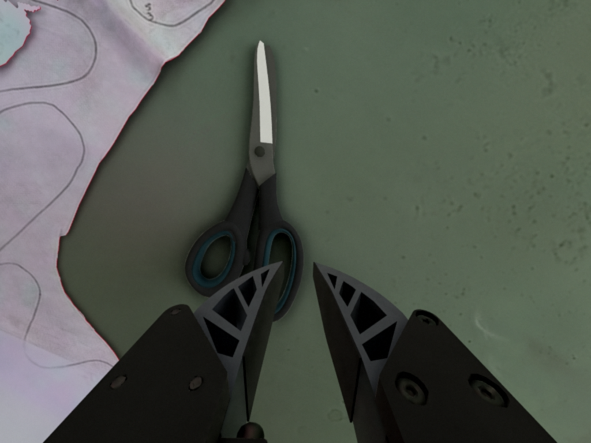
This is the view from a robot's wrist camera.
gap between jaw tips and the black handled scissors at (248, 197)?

About 71 millimetres

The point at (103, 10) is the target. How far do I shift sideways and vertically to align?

141 millimetres to the left / 177 millimetres up

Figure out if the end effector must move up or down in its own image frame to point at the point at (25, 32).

Up

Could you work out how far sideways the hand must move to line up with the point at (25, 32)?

197 millimetres to the left

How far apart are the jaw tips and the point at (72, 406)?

About 250 millimetres

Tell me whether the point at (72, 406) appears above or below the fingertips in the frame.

Below

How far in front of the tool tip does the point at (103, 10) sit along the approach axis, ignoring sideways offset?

About 67 millimetres

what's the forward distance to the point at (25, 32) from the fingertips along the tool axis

About 62 millimetres

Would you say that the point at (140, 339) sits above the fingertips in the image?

No

